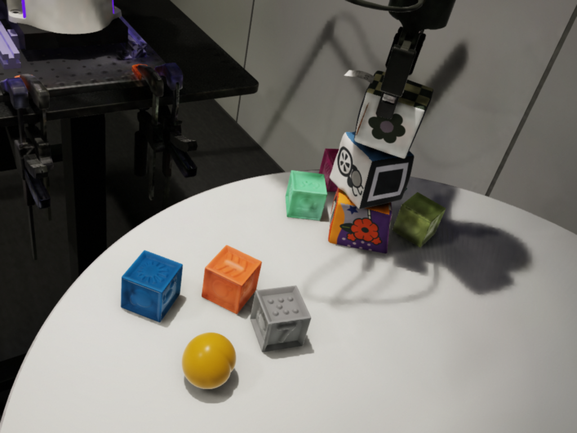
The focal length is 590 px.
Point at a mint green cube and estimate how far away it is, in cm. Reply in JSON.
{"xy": [305, 198], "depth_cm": 90.8}
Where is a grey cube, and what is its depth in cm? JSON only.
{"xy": [271, 319], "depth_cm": 69.3}
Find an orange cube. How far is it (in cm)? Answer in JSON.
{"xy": [228, 268], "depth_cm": 74.2}
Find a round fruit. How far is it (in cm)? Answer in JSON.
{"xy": [202, 354], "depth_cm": 63.2}
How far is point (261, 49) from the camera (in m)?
2.286
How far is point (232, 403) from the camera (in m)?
0.654
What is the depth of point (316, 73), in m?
2.031
